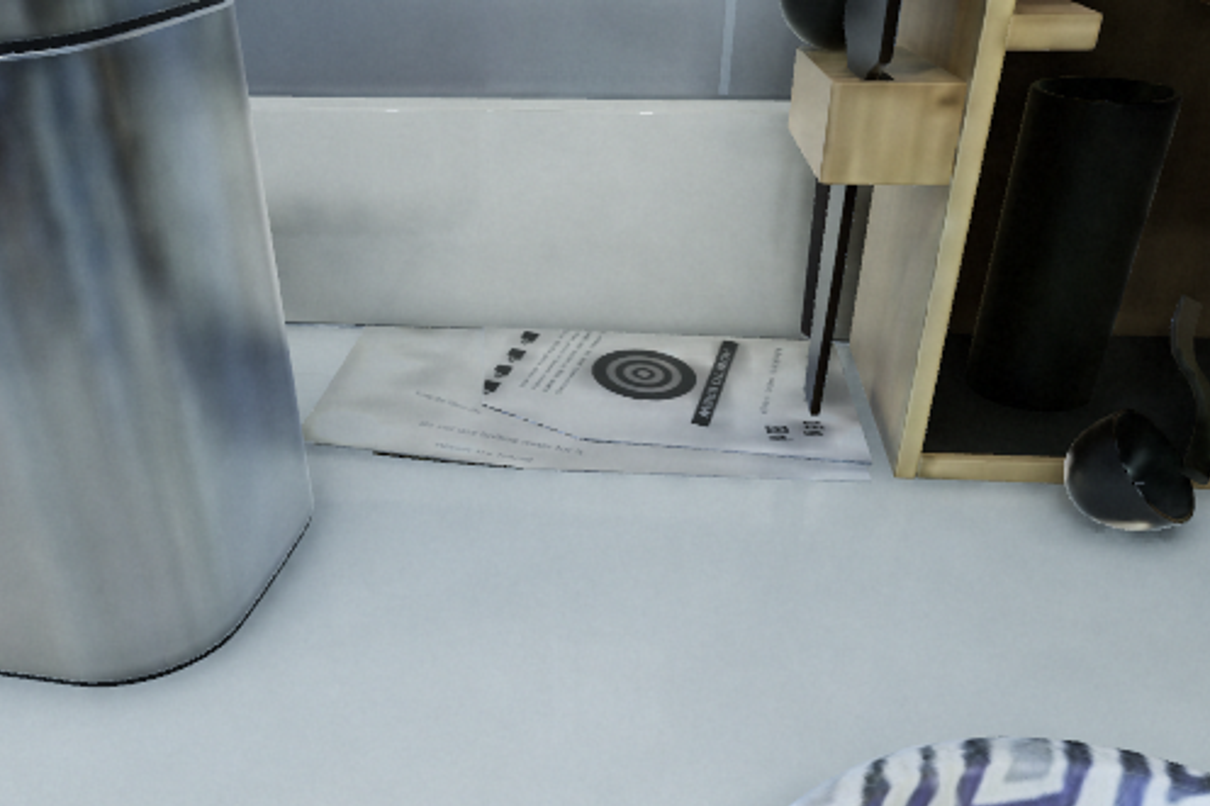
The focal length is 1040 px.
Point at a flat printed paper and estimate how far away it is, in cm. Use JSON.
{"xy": [427, 385], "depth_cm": 44.9}
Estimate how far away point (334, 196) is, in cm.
47.3
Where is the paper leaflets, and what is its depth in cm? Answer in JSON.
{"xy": [760, 390], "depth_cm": 43.7}
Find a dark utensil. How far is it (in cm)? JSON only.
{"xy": [841, 225], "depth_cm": 34.8}
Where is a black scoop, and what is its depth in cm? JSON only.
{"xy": [1116, 454], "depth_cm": 33.1}
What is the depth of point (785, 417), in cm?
41.7
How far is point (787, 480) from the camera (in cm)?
38.1
